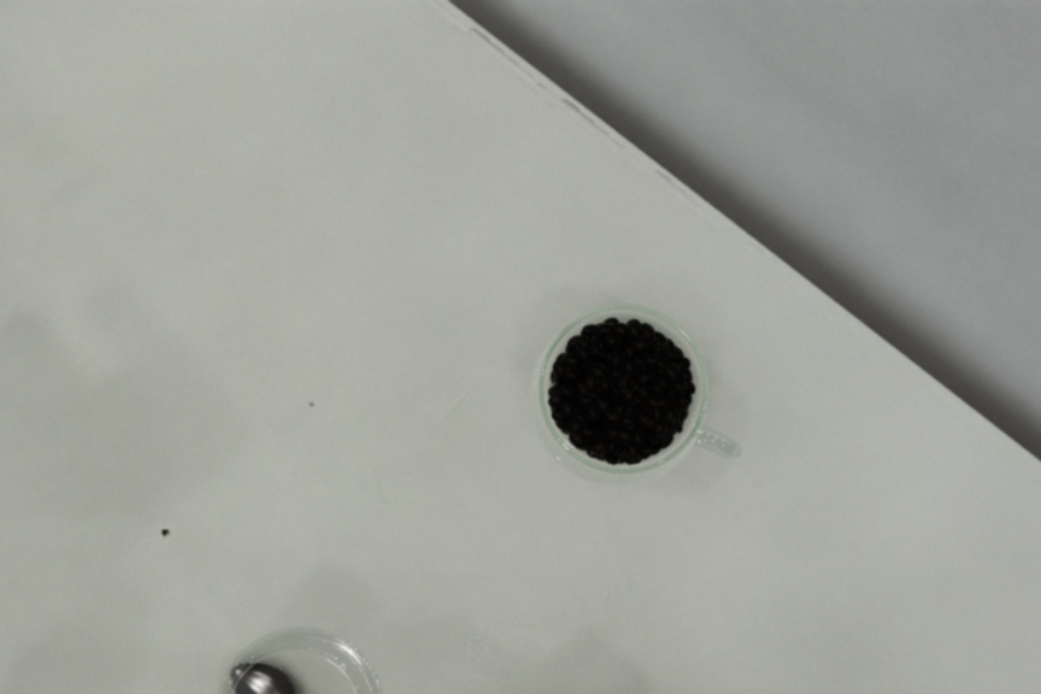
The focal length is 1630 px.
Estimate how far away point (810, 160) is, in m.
0.843
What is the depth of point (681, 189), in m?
0.947
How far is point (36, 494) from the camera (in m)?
0.909
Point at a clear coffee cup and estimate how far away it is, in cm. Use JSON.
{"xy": [622, 477], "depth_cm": 87.3}
